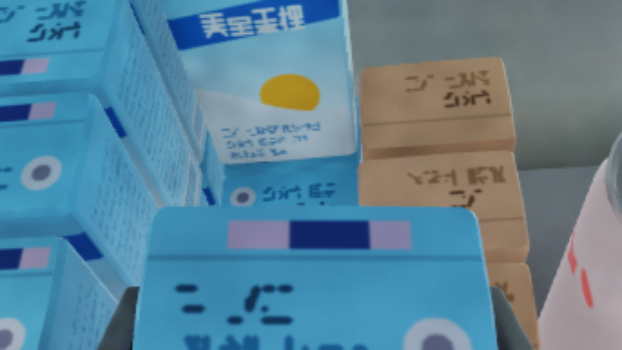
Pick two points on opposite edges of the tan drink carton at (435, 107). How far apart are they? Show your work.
Actual size ≈ 5.0 cm
Opposite edges: (359, 113), (510, 103)
Size in the image = √((510 - 359)² + (113 - 103)²) = 151 px
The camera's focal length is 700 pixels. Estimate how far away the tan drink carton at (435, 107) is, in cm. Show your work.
Distance from the camera = focal length × actual size / size in the image = 700 × 5.0 / 151 = 23.2 cm
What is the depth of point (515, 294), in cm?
20.0
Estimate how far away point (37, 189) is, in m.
0.156
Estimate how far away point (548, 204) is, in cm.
33.5
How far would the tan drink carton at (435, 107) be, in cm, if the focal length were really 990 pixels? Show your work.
Distance from the camera = focal length × actual size / size in the image = 990 × 5.0 / 151 = 32.8 cm
